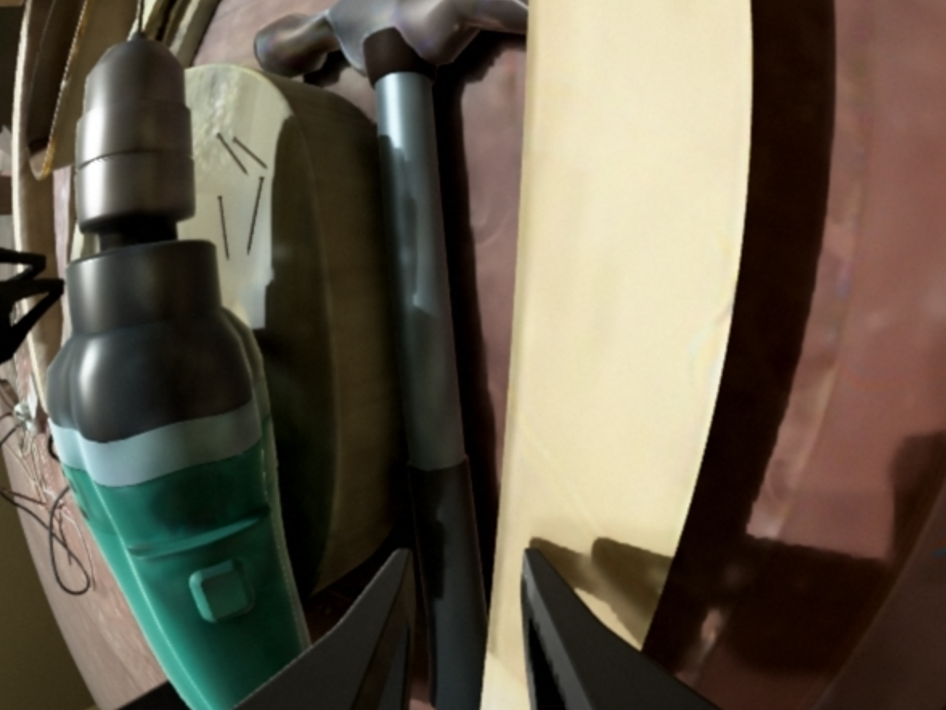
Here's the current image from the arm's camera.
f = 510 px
the green corded power drill at column 140, row 342 approach depth from fingertips (cm) = 2.5
the surface at column 609, row 522 along-axis offset from the jaw tips (cm) = 1.4
required lateral move for the green corded power drill at column 140, row 342 = left
Euclidean distance to the surface at column 546, row 45 from fingertips (cm) = 11.4
depth at the surface at column 225, row 403 (cm) = 12.5
in-plane offset from the tool axis to the surface at column 225, row 403 (cm) = left 6.4, up 2.3
the surface at column 609, row 522 left or right of hand = right
